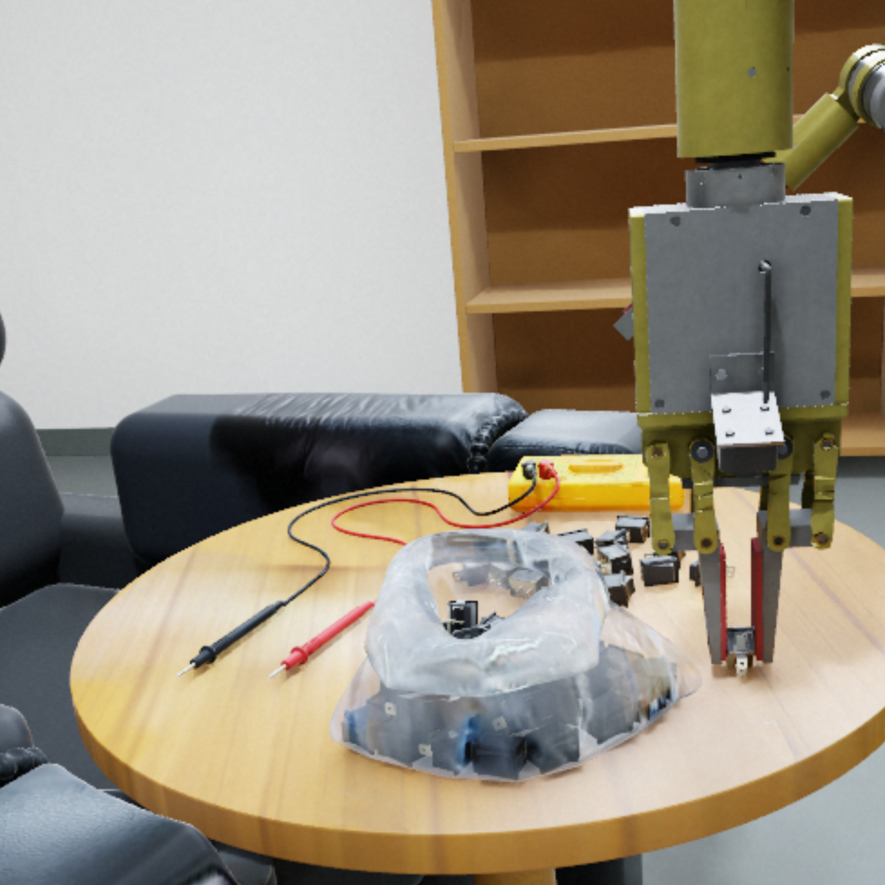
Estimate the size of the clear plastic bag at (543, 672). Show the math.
Physical span ≈ 13.8 cm
Edges: (371, 615), (664, 713)
Span in pixels = √((664 − 371)² + (713 − 615)²) = 309 px
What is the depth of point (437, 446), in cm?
94.9
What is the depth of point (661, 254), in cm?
48.1
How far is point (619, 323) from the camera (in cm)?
120.8
